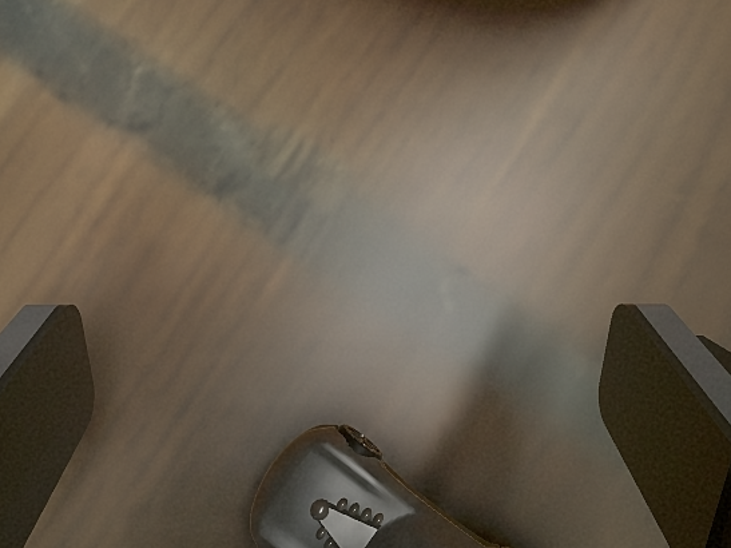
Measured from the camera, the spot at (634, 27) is 0.167 m away.
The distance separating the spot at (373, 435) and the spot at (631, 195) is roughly 0.083 m.
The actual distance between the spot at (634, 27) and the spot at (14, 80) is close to 0.148 m.
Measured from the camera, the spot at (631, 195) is 0.166 m away.
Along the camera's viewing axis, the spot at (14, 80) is 0.163 m out.
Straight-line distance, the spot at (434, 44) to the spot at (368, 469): 0.099 m.
